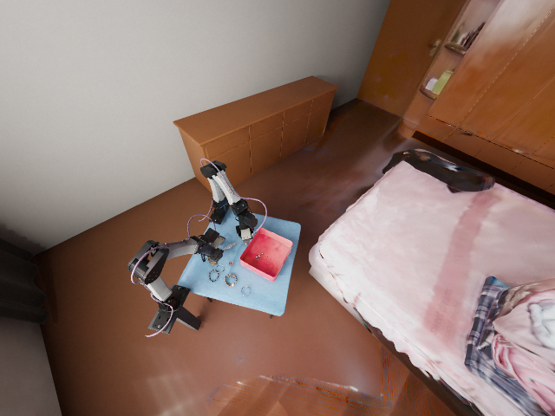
Taking depth into account, the red box @ (265, 269) and the spot at (62, 236) are 185 centimetres apart.
The distance from the spot at (292, 126) to the spot at (227, 240) is 165 centimetres.
distance from the spot at (50, 83) to the spot at (192, 7) is roughly 103 centimetres
Compared with the spot at (192, 7), the spot at (292, 126) is farther from the lens by 93 centimetres.
The distance from the camera to the red box @ (265, 269) is 117 centimetres.
The distance separating the spot at (225, 250) and the spot at (142, 158) is roughly 126 centimetres.
Of the spot at (142, 158) and the spot at (227, 240), the one nearer the lens is the spot at (227, 240).
Out of the spot at (50, 83) and the spot at (62, 236), the one further from the camera is the spot at (62, 236).
